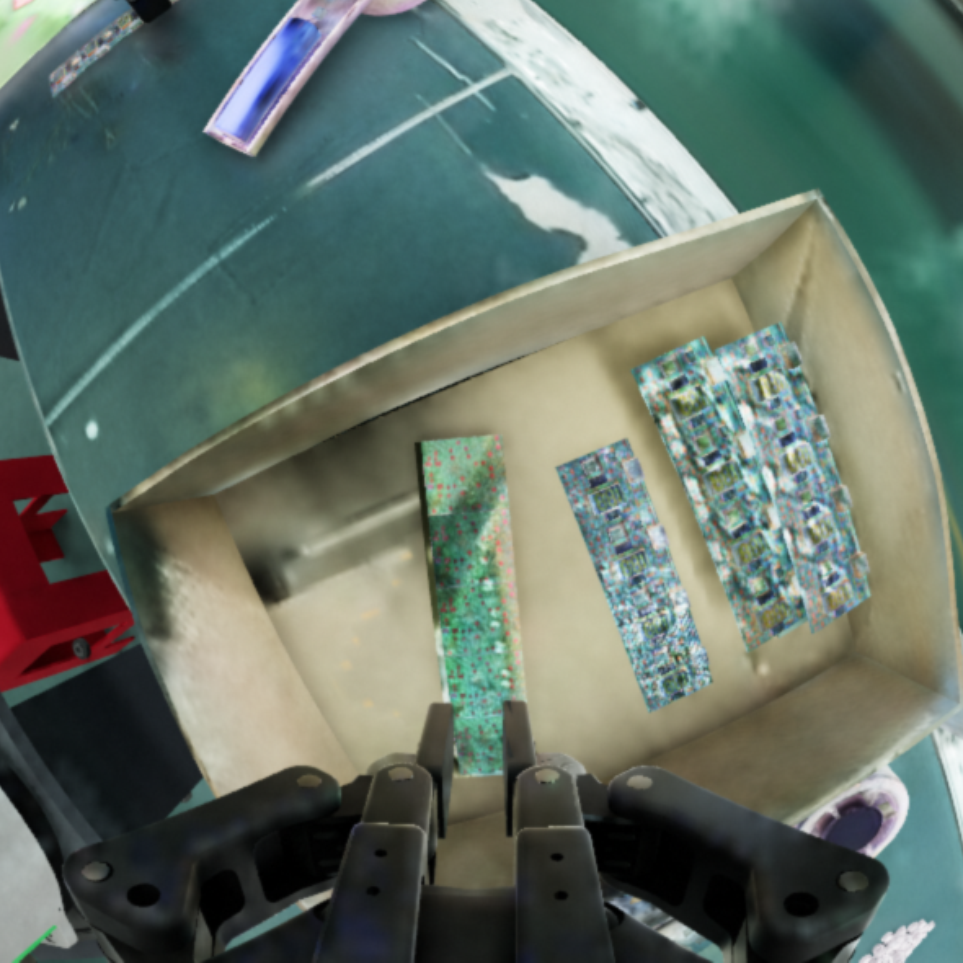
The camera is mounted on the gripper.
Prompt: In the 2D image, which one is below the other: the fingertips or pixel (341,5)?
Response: the fingertips

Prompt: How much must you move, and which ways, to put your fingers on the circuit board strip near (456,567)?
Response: 9 millimetres left, 37 millimetres up, 61 millimetres forward

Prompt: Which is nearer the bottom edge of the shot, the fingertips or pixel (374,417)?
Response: the fingertips

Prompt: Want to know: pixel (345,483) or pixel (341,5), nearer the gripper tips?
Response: pixel (345,483)

